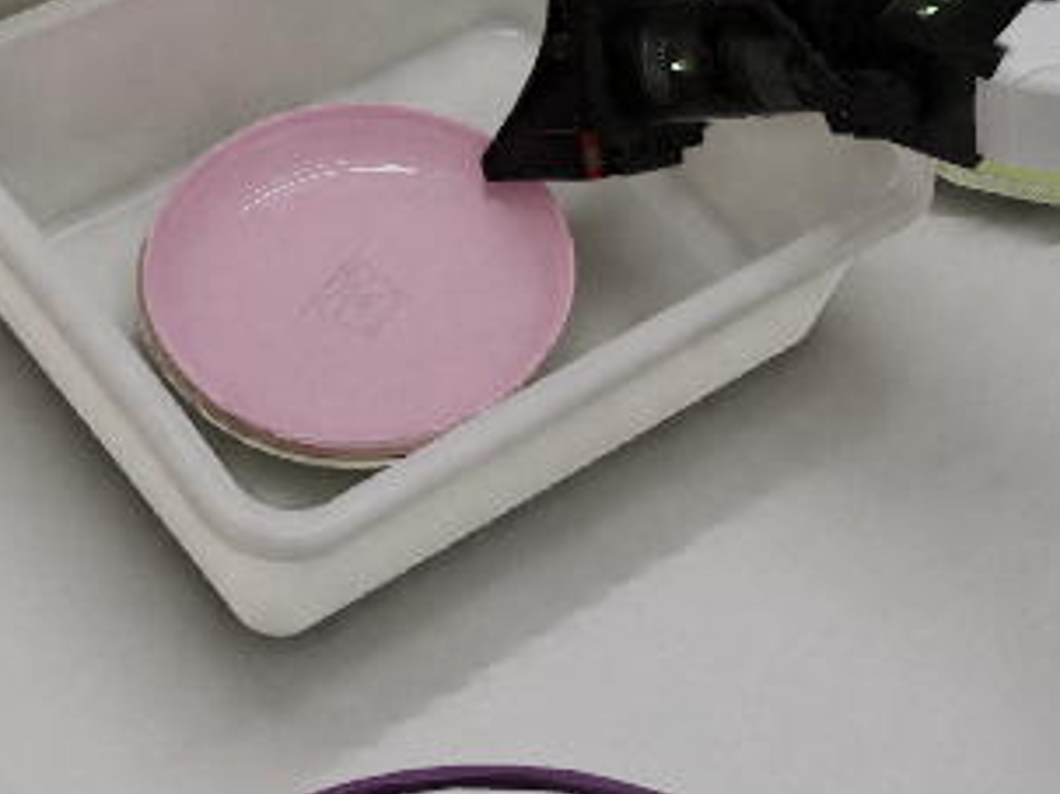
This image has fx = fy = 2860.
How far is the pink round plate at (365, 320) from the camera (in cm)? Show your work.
True span ≈ 19.8 cm
Opposite edges: (144, 274), (572, 274)
Apparent span = 572 − 144 = 428 px
Distance = focal length × true span ÷ apparent span = 2860 × 19.8 ÷ 428 = 132.3 cm
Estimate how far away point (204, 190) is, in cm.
136.2
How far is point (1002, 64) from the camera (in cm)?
117.0
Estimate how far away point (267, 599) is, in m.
1.206
